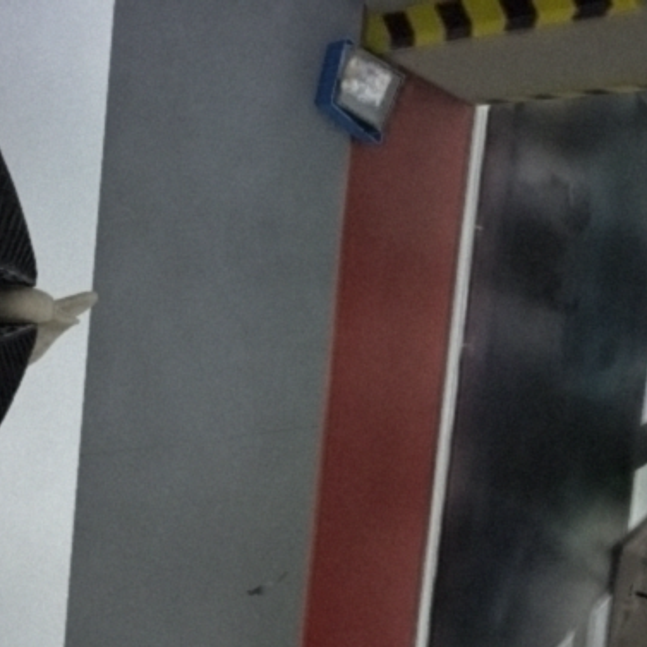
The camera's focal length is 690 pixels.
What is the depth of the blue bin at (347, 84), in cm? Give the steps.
Real size ≈ 24.4 cm
Edge pixels: (320, 76), (394, 103)
Size in the image = √((394 − 320)² + (103 − 76)²) = 79 px
Distance = focal length × real size ÷ size in the image = 690 × 24.4 ÷ 79 = 213.1 cm
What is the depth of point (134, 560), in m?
1.71
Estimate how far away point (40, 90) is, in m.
0.54
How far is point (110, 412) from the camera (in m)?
1.60
